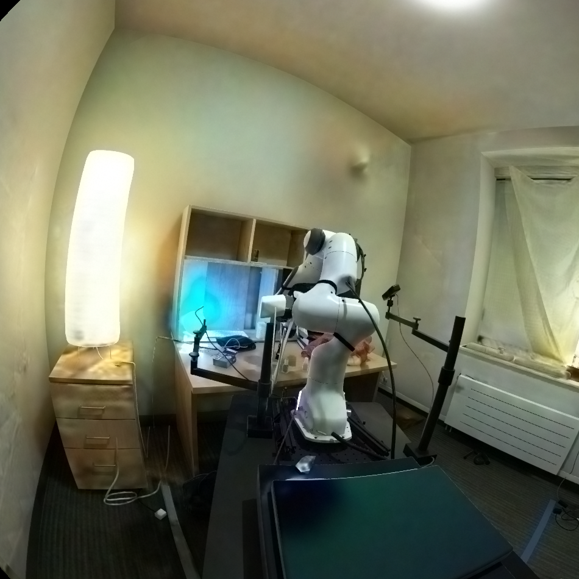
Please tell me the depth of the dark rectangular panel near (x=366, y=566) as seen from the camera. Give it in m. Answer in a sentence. The camera's distance to the dark rectangular panel near (x=366, y=566) comes out to 0.24 m.
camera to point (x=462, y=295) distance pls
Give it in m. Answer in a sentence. The distance from the camera to point (x=462, y=295) is 2.15 m.
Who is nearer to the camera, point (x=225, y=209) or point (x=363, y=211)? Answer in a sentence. For point (x=225, y=209) versus point (x=363, y=211), closer to the camera is point (x=225, y=209).
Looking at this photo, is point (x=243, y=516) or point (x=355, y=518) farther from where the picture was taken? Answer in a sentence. Of the two, point (x=243, y=516) and point (x=355, y=518), the farther is point (x=243, y=516).
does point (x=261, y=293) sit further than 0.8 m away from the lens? Yes
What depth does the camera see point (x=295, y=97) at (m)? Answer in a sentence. Point (x=295, y=97) appears at a camera distance of 1.86 m.
